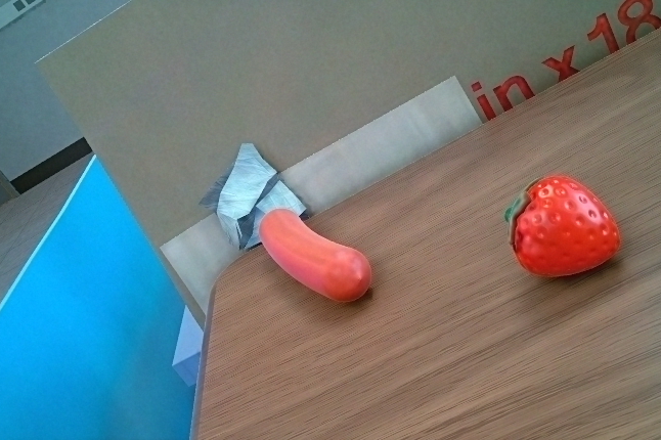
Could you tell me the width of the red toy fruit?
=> Roughly 36 millimeters.
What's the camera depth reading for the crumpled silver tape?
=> The camera is 489 millimeters from the crumpled silver tape.
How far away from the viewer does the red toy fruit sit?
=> Roughly 288 millimeters.
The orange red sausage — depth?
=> That's 418 millimeters.
